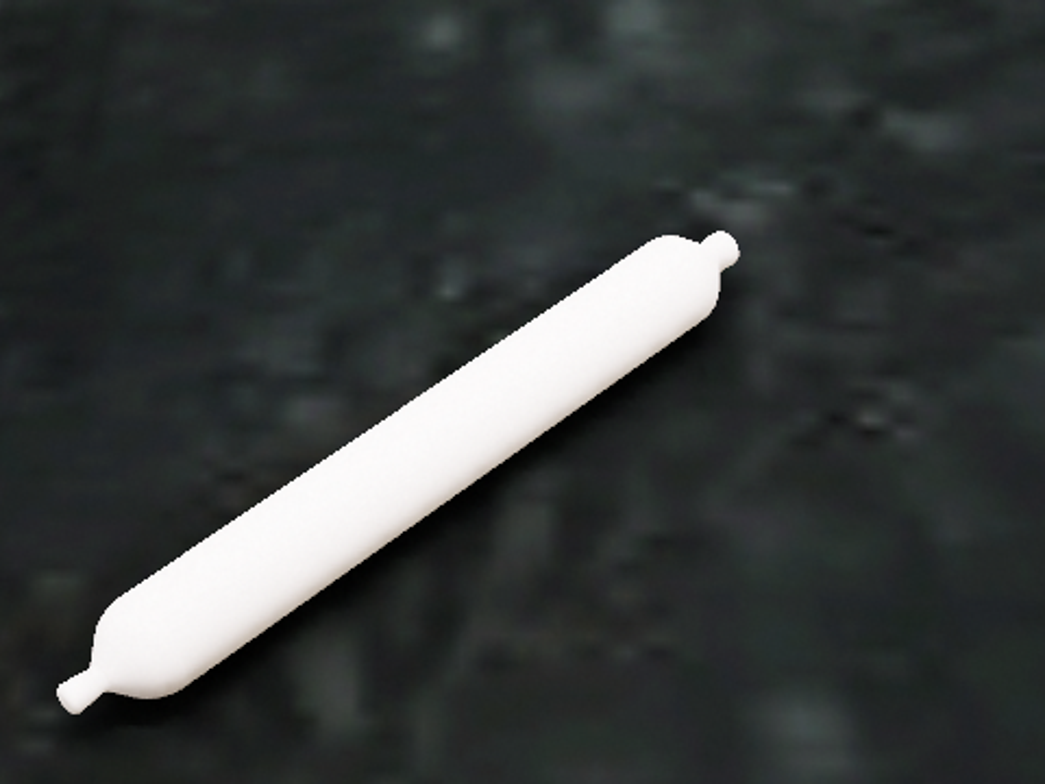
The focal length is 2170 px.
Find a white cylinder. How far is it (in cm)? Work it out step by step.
Pixel: (423, 467)
Edge pixels: (369, 431), (427, 513)
Span in pixels = √((427 - 369)² + (513 - 431)²) = 100 px
Actual span ≈ 1.1 cm
Distance from the camera = focal length · actual span / span in pixels = 2170 · 1.1 / 100 = 23.9 cm
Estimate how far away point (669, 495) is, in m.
0.242
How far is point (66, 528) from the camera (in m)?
0.234
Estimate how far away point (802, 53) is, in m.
0.295
